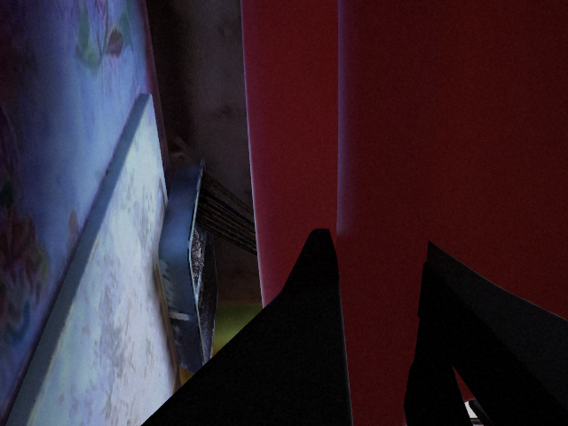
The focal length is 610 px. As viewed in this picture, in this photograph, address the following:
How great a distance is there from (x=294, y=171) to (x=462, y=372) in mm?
340

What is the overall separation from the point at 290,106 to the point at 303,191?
0.199ft

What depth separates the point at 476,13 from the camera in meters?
0.10

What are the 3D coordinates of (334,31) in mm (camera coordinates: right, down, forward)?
(33, -121, 409)

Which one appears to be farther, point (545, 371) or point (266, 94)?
point (266, 94)

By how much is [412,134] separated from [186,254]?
0.49 metres

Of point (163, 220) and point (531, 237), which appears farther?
point (163, 220)

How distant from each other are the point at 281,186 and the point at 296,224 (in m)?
0.03

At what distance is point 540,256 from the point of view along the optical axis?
0.14 m

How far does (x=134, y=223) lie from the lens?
48.7cm

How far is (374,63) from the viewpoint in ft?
0.27

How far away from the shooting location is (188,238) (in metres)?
0.57

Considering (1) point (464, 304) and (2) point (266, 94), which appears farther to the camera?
(2) point (266, 94)

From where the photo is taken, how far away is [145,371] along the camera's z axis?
20.35 inches

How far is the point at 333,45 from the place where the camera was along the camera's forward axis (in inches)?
16.18

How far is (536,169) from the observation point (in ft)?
0.40

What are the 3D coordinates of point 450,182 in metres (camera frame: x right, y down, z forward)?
(0.031, -0.006, 0.115)

